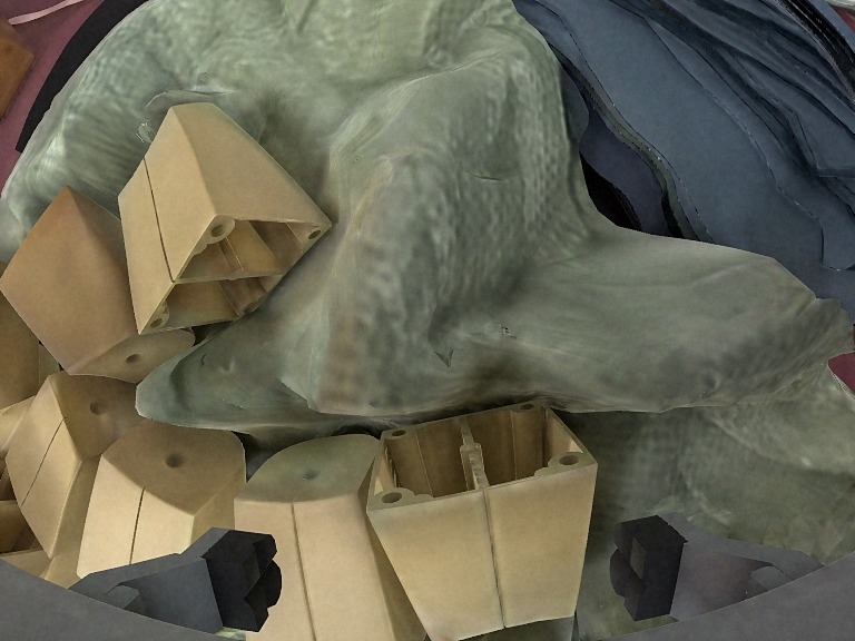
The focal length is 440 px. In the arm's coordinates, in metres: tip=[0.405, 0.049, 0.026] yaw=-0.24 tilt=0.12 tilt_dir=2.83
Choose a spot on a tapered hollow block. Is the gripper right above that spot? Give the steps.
Tapered hollow block: pixel (197, 184)
Spot straight below the gripper: (449, 540)
Gap right in the image ≈ -0.065 m
Gap up in the image ≈ 0.093 m
Image right, in the arm's axes = (cos(yaw), sin(yaw)) = (cos(-0.24), sin(-0.24)) = (0.971, -0.238)
Image up, in the arm's axes = (-sin(yaw), cos(yaw)) = (0.238, 0.971)
Move = gap right · image right + gap up · image up = -0.065 · (0.971, -0.238) + 0.093 · (0.238, 0.971) = (-0.041, 0.106) m
Goal = tip + move = (0.405, 0.049) + (-0.041, 0.106) = (0.364, 0.155) m
Length of the move = √((-0.041)² + 0.106²) = 0.114 m
Lined up (within 0.02 m)? 0.114 ≥ 0.02, so no
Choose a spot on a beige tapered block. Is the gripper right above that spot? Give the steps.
Beige tapered block: pixel (498, 491)
Spot straight below the gripper: (449, 540)
Gap right in the image ≈ 0.012 m
Gap up in the image ≈ 0.014 m
Image right, in the arm's axes = (cos(yaw), sin(yaw)) = (cos(-0.24), sin(-0.24)) = (0.971, -0.238)
Image up, in the arm's axes = (-sin(yaw), cos(yaw)) = (0.238, 0.971)
Move = gap right · image right + gap up · image up = 0.012 · (0.971, -0.238) + 0.014 · (0.238, 0.971) = (0.015, 0.011) m
Goal = tip + move = (0.405, 0.049) + (0.015, 0.011) = (0.420, 0.060) m
Length of the move = √(0.015² + 0.011²) = 0.019 m
Lined up (within 0.02 m)? 0.019 < 0.02, so yes
